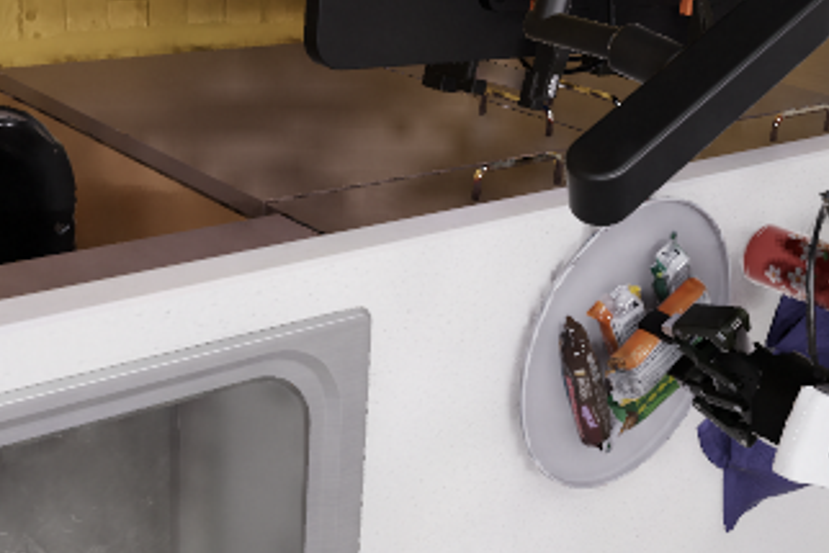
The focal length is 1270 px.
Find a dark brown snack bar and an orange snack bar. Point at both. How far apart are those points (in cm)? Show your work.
Dark brown snack bar: pixel (593, 402), depth ≈ 105.4 cm
Orange snack bar: pixel (644, 353), depth ≈ 100.3 cm
Gap in the image plane ≈ 5.3 cm
Depth gap = 105.4 − 100.3 = 5.1 cm
Straight-line distance = √(gap in the image plane² + depth gap²) = √(5.3² + 5.1²) = 7.4 cm
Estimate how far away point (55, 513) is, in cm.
93.3
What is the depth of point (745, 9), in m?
0.585
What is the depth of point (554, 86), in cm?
98.5
